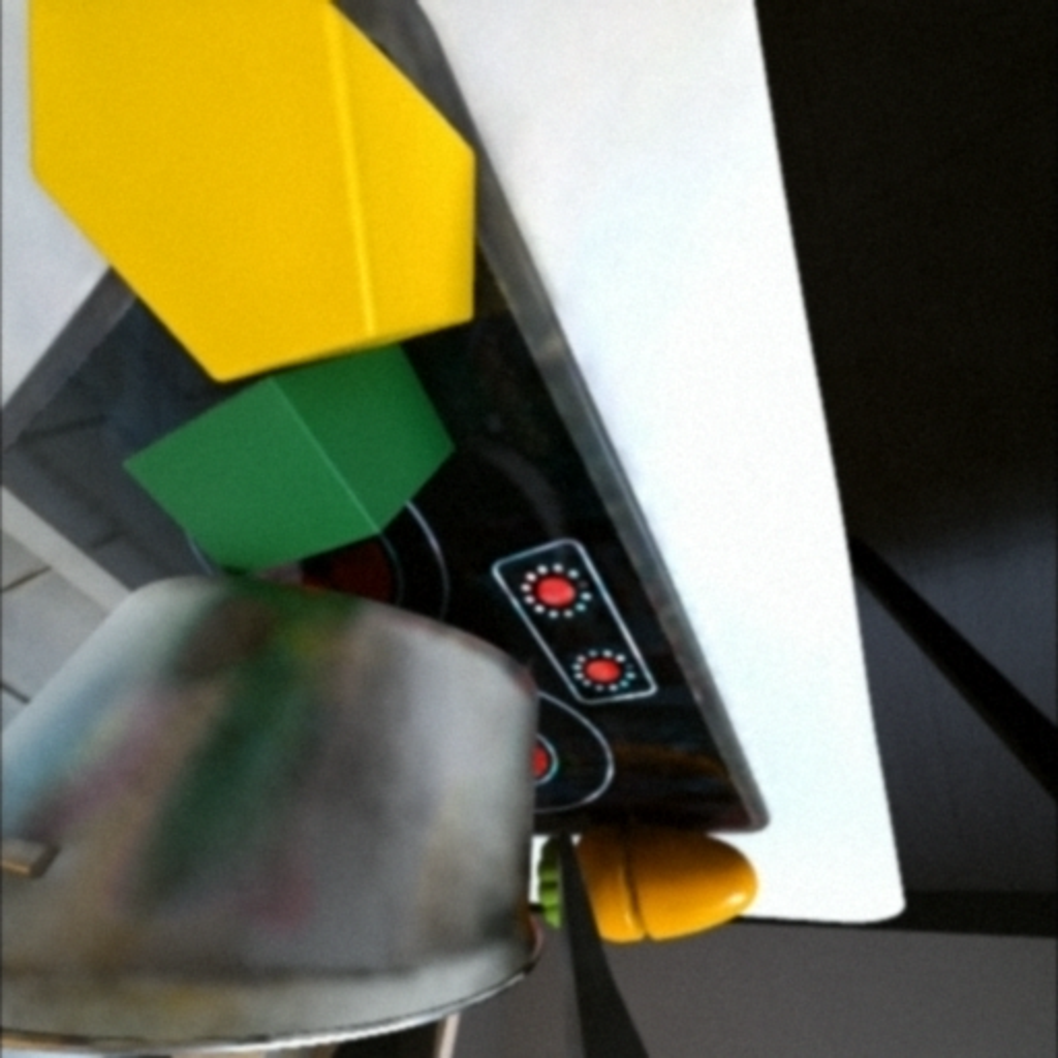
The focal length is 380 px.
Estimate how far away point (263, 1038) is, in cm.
3.9
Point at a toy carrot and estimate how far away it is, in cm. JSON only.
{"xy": [672, 873], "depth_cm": 15.1}
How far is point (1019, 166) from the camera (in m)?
0.41
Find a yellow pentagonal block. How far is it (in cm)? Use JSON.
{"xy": [346, 168], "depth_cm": 3.6}
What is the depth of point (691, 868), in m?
0.15
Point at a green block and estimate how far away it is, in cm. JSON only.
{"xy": [321, 459], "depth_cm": 5.5}
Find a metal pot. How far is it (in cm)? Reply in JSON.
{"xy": [230, 870], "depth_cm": 4.6}
